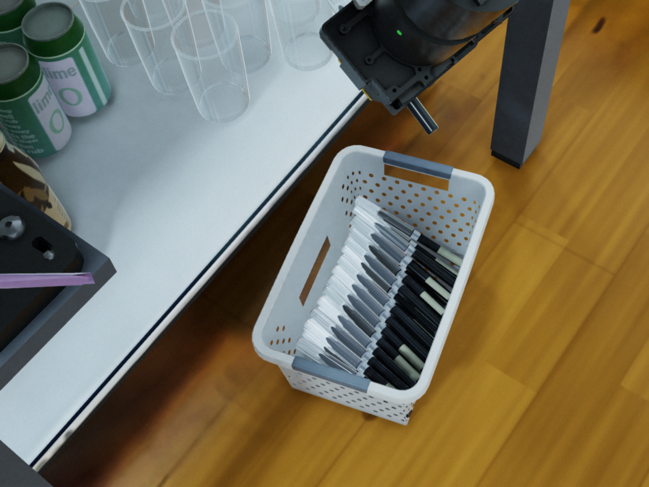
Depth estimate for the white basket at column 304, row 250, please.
about 839 mm
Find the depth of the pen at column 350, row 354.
about 847 mm
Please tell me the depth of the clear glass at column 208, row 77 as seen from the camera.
about 815 mm
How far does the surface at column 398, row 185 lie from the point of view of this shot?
about 896 mm
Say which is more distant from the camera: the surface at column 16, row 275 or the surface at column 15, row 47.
the surface at column 15, row 47
